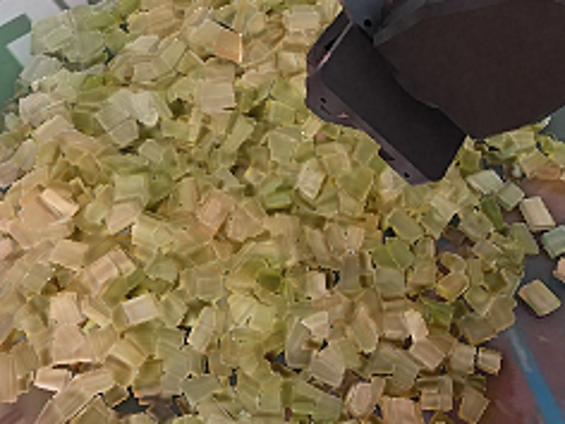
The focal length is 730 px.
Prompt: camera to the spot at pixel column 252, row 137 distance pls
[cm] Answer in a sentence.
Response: From the viewpoint of this photo, the spot at pixel column 252, row 137 is 42.8 centimeters away.

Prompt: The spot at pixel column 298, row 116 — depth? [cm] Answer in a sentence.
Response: Along the camera's viewing axis, the spot at pixel column 298, row 116 is 43.9 centimeters out.

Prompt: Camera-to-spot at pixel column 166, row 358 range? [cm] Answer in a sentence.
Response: The estimated depth of the spot at pixel column 166, row 358 from the camera is 38.9 centimeters.

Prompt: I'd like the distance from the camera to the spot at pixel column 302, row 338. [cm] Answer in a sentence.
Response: The camera sees the spot at pixel column 302, row 338 at a depth of 39.0 centimeters.

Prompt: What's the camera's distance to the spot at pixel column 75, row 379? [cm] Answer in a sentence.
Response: The spot at pixel column 75, row 379 has a depth from the camera of 38.9 centimeters.

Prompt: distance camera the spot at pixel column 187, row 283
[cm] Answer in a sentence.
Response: From the lens, the spot at pixel column 187, row 283 is about 40.8 centimeters away.

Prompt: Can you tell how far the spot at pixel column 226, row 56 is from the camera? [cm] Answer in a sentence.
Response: The estimated depth of the spot at pixel column 226, row 56 from the camera is 41.3 centimeters.

